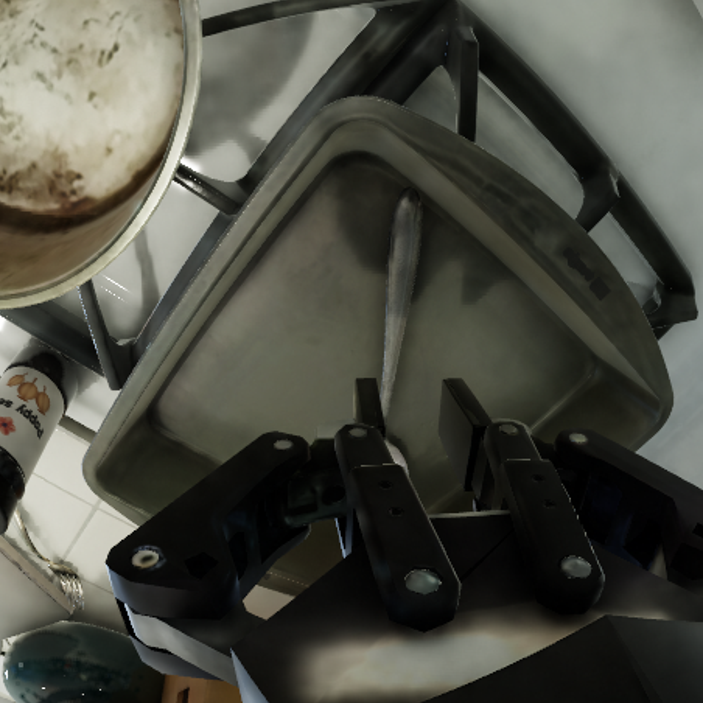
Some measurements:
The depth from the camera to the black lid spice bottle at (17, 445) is 21 centimetres.
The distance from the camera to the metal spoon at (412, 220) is 21 centimetres.
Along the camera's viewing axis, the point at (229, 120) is 23 centimetres out.
